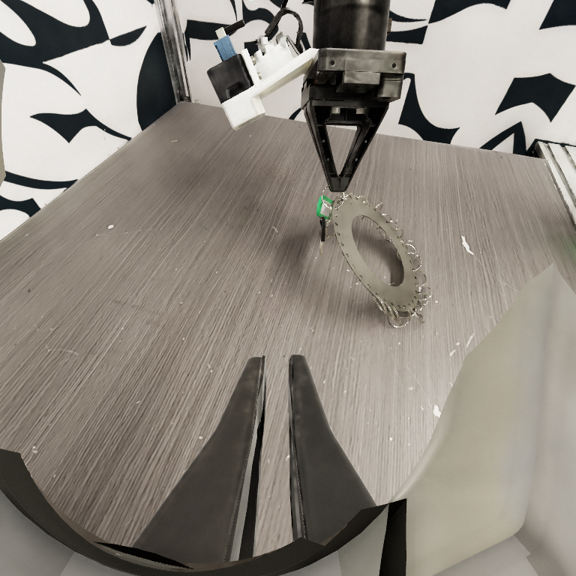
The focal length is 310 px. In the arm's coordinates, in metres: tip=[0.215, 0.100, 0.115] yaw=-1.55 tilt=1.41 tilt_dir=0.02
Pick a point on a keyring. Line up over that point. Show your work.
Keyring: at (345, 215)
Spot straight below the gripper: (274, 461)
Gap right in the image: about 0.064 m
Gap up in the image: about 0.207 m
Image right, in the arm's axes = (cos(yaw), sin(yaw)) = (cos(-1.55), sin(-1.55)) = (0.021, -1.000)
Image up, in the arm's axes = (-sin(yaw), cos(yaw)) = (1.000, 0.021)
Move = gap right * image right + gap up * image up = 0.064 * (0.021, -1.000) + 0.207 * (1.000, 0.021) = (0.208, -0.060) m
New position = tip + move = (0.215, 0.100) + (0.208, -0.060) = (0.423, 0.040) m
Length of the move = sqrt(0.208^2 + (-0.060)^2) = 0.216 m
Lined up already (within 0.02 m)? 0.216 >= 0.02, so no
